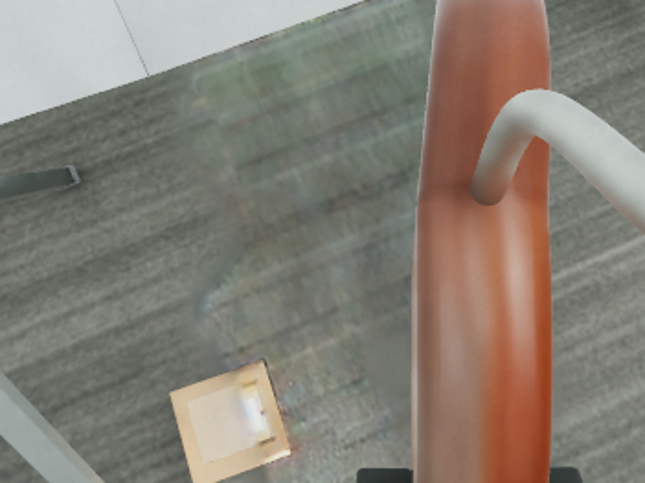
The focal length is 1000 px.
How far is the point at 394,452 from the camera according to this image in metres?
1.295

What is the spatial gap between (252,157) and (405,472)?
130.7cm

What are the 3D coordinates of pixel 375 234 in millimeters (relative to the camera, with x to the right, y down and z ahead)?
(74, -11, 1380)

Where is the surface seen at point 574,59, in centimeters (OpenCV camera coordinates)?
(37.2, -26.8, 144.1)

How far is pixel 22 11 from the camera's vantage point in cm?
124.3

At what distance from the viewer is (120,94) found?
1.466 m

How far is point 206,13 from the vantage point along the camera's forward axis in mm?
1377

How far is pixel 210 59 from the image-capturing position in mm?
1475

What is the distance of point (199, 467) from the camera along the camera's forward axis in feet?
4.270

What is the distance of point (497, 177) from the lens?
9.2 cm

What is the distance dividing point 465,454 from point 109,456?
1.269 meters

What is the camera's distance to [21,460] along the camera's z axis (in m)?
1.322

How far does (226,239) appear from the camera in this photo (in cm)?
139.1

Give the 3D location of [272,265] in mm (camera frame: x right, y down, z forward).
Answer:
(-66, 30, 1376)
